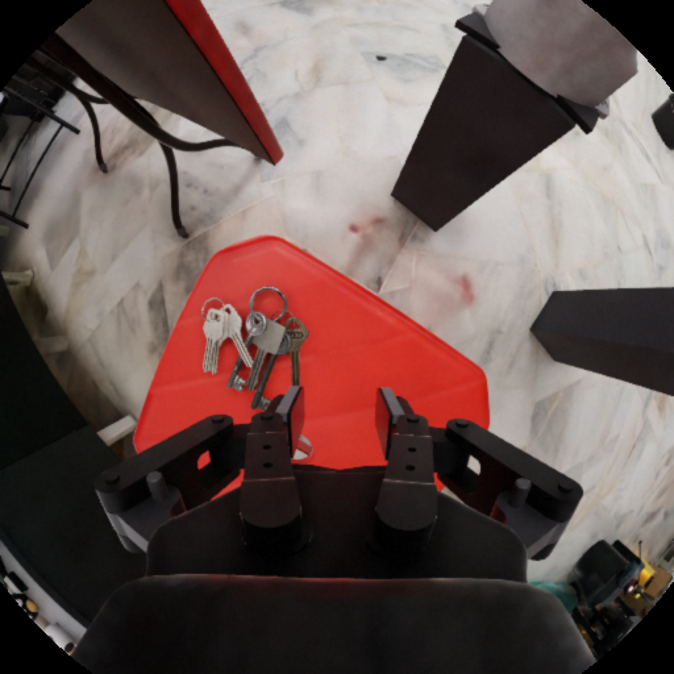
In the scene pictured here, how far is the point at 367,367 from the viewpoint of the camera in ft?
0.694

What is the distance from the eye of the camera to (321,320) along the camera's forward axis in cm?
20.8

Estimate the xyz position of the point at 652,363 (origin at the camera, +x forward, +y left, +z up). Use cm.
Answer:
(27.5, -54.3, -4.6)

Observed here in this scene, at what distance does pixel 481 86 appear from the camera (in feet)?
0.641

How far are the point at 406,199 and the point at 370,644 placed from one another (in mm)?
679

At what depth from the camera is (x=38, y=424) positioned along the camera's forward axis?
330 mm

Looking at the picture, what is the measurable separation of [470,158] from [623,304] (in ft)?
1.395

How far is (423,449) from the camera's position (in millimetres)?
73

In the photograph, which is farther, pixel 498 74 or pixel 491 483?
pixel 498 74

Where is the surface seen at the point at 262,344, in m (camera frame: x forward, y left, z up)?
(0.205, 0.055, -0.005)

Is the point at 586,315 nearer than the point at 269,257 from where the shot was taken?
No

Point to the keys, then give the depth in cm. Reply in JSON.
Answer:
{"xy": [277, 335], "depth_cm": 20.1}

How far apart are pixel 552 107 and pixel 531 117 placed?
3.3 cm

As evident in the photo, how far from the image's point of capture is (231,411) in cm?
21.7

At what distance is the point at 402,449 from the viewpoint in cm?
7.4

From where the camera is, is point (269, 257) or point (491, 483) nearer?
point (491, 483)

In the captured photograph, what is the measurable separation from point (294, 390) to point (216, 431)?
52mm

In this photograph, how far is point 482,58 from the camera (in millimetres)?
159
